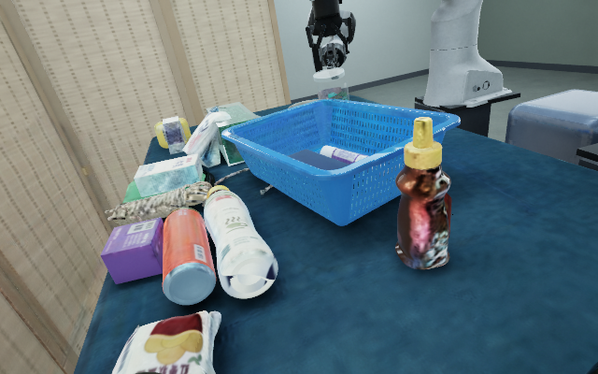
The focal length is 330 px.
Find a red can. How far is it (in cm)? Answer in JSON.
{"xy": [178, 280], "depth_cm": 35.4}
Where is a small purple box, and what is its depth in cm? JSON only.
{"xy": [135, 260], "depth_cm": 41.3}
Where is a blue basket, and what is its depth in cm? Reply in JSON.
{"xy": [314, 116], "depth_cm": 72.4}
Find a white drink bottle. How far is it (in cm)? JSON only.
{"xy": [249, 257], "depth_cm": 34.0}
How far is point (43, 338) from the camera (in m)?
0.993
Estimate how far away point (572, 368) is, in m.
0.247
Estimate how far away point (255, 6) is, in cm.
145.1
